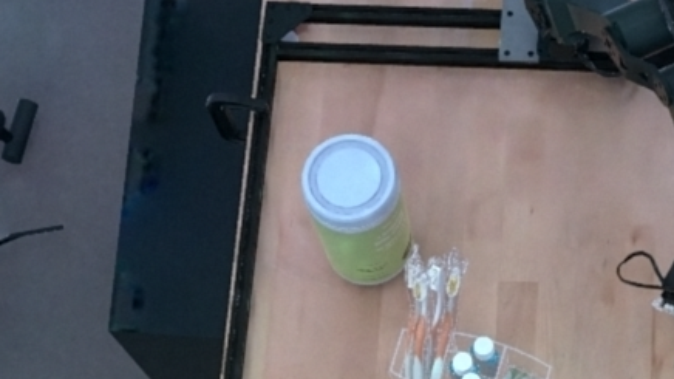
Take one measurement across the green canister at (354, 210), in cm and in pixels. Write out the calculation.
Actual size ≈ 10.4 cm
Edge pixels: (315, 224), (403, 194)
Apparent size = √((403 − 315)² + (224 − 194)²) = 93 px
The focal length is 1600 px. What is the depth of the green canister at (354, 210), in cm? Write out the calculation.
Distance = focal length × actual size ÷ apparent size = 1600 × 10.4 ÷ 93 = 178.9 cm
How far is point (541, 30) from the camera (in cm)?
191.3
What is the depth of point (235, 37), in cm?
236.3
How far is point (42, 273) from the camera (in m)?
2.872
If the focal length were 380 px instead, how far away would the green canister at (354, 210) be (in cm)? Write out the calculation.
Distance = focal length × actual size ÷ apparent size = 380 × 10.4 ÷ 93 = 42.5 cm
